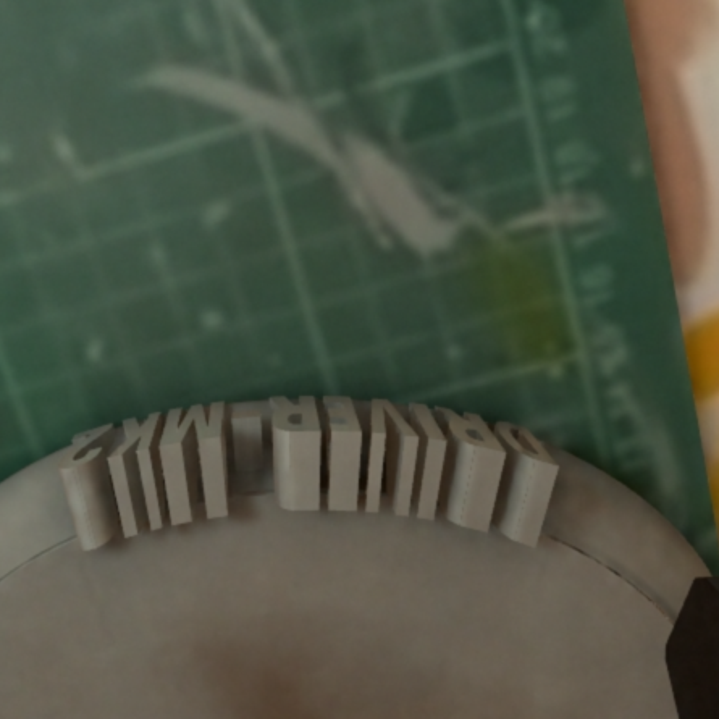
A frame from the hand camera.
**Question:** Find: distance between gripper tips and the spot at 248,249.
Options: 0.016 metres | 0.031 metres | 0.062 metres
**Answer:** 0.062 metres

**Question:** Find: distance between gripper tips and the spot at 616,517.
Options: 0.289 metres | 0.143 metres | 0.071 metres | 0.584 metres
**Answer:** 0.071 metres

